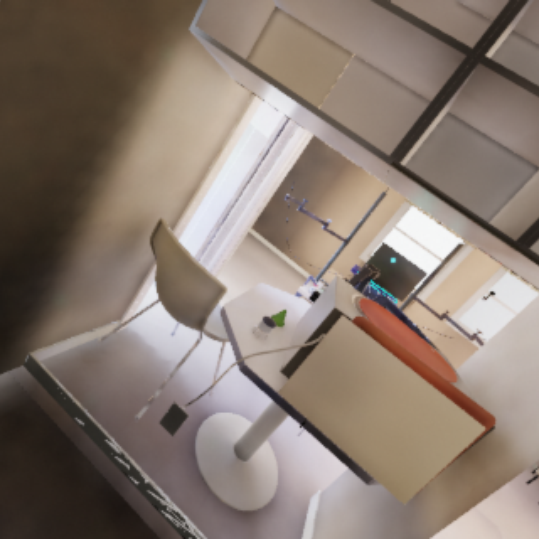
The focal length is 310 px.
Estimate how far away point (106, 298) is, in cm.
147.3
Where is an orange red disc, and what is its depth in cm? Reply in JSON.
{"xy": [394, 347], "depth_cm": 84.8}
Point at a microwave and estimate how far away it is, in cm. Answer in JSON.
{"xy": [309, 337], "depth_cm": 92.8}
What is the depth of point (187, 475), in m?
1.320
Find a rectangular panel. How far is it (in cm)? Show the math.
Position in the image: (373, 384)
Edges: (346, 452), (414, 371)
Span in pixels = sqrt((414 - 346)**2 + (452 - 371)**2) = 106 px
Physical span ~ 30.6 cm
Depth = focal length * physical span / span in pixels = 310 * 30.6 / 106 = 89.5 cm
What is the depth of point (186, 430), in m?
1.494
